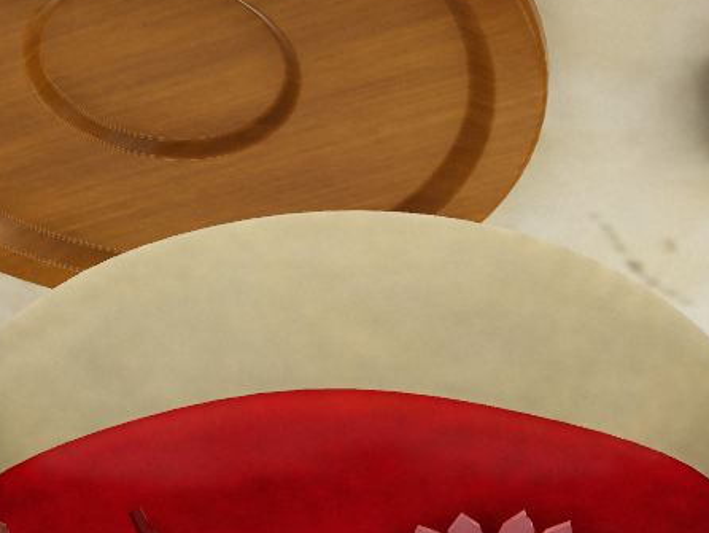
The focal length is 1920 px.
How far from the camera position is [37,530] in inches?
5.09

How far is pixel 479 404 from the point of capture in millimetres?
124

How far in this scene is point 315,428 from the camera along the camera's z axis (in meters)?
0.12

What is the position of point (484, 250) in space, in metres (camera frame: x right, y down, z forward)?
(0.009, -0.001, 0.130)

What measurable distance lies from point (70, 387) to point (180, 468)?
11 millimetres

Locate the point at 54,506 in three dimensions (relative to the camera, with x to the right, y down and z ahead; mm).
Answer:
(-20, 16, 128)

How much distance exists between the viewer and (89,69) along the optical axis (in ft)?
0.89

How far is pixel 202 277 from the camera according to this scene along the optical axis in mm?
129

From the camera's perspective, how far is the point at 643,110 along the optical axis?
0.937 feet

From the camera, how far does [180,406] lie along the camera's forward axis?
4.95 inches

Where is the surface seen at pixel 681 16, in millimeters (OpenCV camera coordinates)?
(46, -35, 268)

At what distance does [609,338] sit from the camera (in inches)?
5.12

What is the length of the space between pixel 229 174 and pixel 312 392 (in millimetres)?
165

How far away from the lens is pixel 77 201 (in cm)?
29.3
